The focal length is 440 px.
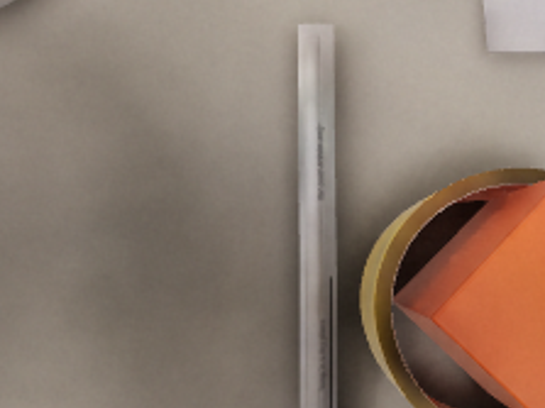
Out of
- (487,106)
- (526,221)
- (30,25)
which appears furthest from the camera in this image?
(30,25)

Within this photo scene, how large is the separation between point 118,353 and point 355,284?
88 millimetres

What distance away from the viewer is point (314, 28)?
0.528 ft

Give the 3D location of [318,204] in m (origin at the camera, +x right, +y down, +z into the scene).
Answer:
(0.017, 0.001, 0.147)

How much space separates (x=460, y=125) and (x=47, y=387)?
175 mm

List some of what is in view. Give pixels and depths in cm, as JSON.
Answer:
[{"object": "white paper wrapped straw", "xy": [323, 155], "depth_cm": 15.3}]

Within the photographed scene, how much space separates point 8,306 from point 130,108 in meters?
0.084

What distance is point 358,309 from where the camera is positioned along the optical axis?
15.1 centimetres

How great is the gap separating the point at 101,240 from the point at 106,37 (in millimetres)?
74

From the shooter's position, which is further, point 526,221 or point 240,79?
point 240,79

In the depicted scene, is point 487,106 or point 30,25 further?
point 30,25

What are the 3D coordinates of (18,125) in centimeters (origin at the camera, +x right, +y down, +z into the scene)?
(-9.0, -2.6, 17.3)

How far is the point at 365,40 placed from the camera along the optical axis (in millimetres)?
166

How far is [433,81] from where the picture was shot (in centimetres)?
16.1

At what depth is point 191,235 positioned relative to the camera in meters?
0.161

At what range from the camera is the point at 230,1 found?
173mm

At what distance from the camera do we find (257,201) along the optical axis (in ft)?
0.527

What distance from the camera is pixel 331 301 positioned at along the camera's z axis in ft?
0.472
